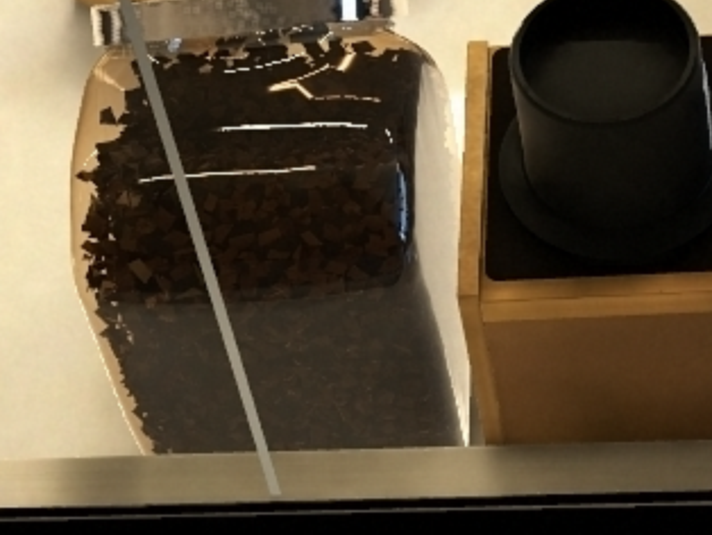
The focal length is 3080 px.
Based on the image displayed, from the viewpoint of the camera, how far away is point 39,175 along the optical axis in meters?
1.418

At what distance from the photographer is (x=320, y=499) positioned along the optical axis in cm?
117.9

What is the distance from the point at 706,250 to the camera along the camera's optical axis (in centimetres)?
110.1

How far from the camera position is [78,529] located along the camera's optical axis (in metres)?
1.196

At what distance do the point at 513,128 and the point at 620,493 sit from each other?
144 mm

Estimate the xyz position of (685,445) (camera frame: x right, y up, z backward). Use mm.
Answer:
(125, -68, -1170)

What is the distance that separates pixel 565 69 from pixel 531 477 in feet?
0.578

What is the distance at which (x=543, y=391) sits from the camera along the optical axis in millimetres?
1153

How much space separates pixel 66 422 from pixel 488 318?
288 mm

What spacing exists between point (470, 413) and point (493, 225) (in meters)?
0.205

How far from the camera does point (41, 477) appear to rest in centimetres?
120.4

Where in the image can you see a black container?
(595, 60)

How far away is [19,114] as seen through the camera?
56.72 inches

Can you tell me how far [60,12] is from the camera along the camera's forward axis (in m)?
1.474

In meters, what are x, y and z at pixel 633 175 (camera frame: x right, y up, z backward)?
(0.097, 0.032, -1.071)
